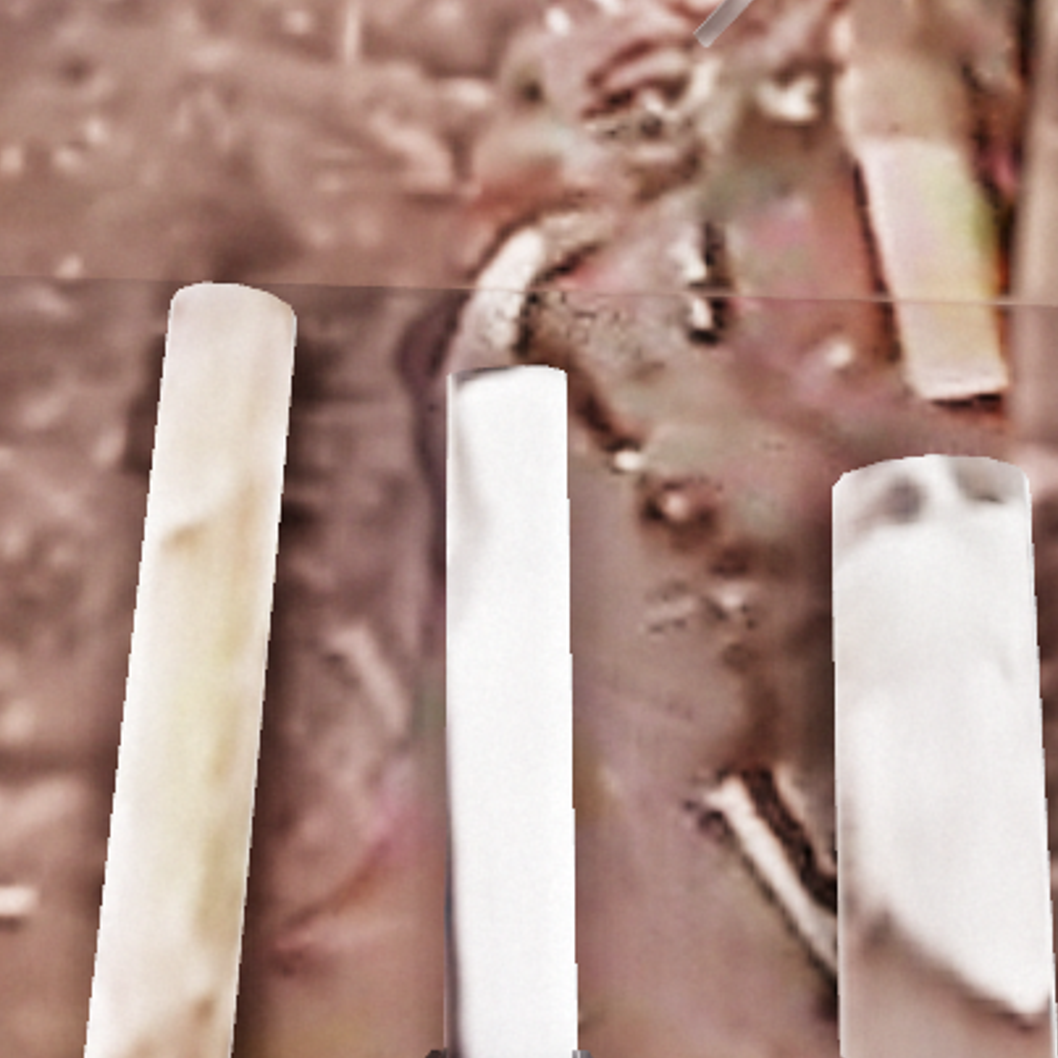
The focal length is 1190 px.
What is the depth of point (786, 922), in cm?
17.0
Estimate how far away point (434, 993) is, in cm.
16.8
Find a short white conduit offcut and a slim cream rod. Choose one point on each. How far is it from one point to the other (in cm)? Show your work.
Short white conduit offcut: pixel (925, 712), depth: about 15.1 cm
Slim cream rod: pixel (195, 502), depth: about 16.5 cm
Offset across the image: about 10.0 cm
Depth offset = 16.5 - 15.1 = 1.4 cm
Total distance = sqrt(offset across the image^2 + depth offset^2) = sqrt(10.0^2 + 1.4^2) = 10.1 cm
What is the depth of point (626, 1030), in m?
0.167
